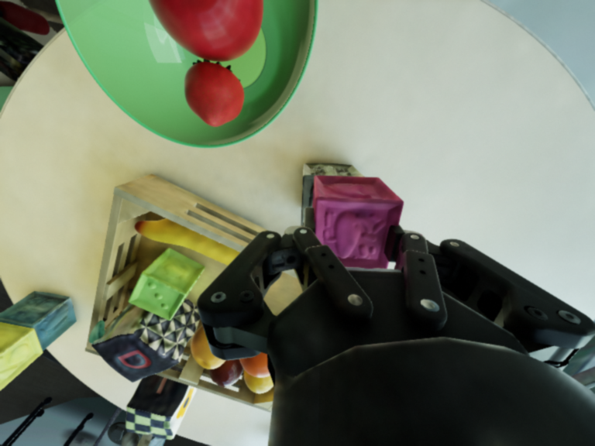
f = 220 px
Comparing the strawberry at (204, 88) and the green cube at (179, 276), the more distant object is the green cube.
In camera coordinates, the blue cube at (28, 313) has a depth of 12.5 inches.
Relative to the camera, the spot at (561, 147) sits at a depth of 8.9 inches.
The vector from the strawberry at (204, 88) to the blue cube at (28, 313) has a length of 16.7 inches.
